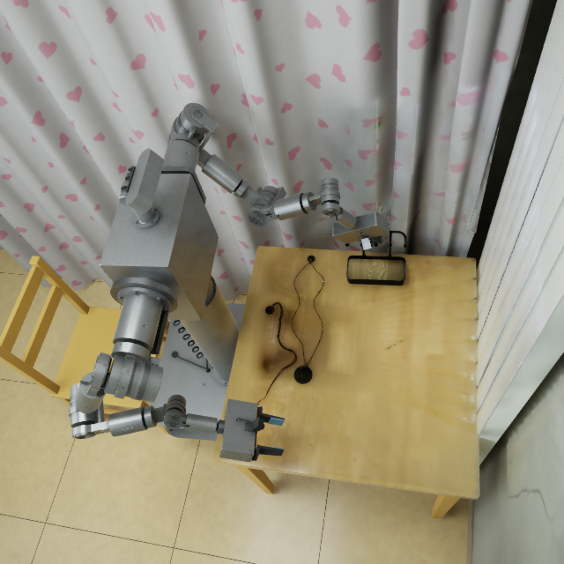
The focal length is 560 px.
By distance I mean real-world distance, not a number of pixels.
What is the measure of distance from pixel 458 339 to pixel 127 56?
131.9cm

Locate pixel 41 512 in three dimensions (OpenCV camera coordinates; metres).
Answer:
(-1.060, 1.017, 2.492)

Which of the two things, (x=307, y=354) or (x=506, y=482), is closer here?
(x=506, y=482)

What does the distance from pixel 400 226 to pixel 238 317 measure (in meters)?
0.799

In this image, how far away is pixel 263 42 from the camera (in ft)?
4.801

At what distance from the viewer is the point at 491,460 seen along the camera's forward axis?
191.0cm

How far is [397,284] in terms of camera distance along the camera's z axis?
1913 millimetres

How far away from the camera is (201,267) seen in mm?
1552

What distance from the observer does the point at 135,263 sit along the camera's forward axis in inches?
52.58

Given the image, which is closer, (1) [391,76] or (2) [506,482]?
(1) [391,76]

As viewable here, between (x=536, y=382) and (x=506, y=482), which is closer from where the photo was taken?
(x=536, y=382)

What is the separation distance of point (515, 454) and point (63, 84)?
168.7 centimetres

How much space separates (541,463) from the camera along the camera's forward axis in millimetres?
1275

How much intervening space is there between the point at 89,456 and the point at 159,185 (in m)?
1.649

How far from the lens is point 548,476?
1209mm

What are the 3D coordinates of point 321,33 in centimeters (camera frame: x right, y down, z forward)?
(10.1, -63.9, 145.5)

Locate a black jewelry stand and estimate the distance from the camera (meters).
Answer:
[395, 269], 1.939 meters

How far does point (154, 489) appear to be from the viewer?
8.102ft
